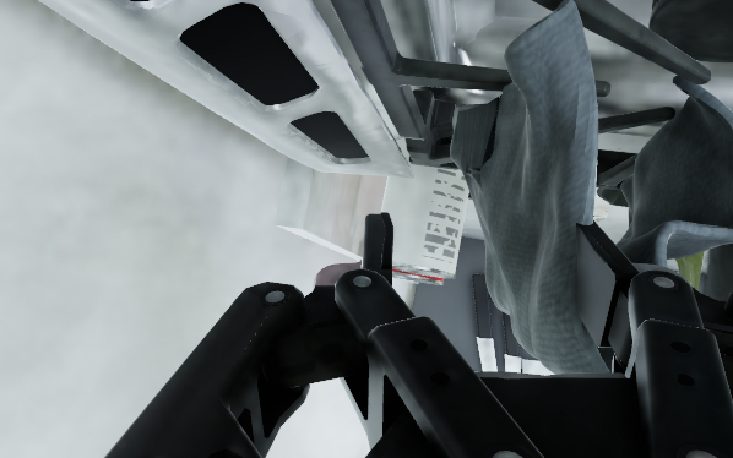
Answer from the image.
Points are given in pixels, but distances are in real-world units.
1. Please determine how far apart the spot at x=606, y=130 and the spot at x=69, y=190 are.
227 millimeters.
2. Depth comparison between the spot at x=441, y=127 and the spot at x=173, y=260: which is farther?
The spot at x=441, y=127.
3. Please identify which of the spot at x=495, y=243 and the spot at x=270, y=179 is nearest the camera.
The spot at x=495, y=243.
4. How far is the spot at x=441, y=127 away from the spot at x=495, y=243?
154 millimeters.
5. Tell me which of the spot at x=69, y=190 and the spot at x=606, y=130 sits nearer to the lens.
The spot at x=69, y=190.
6. What's the camera depth reading for the spot at x=146, y=94?
238 millimeters.
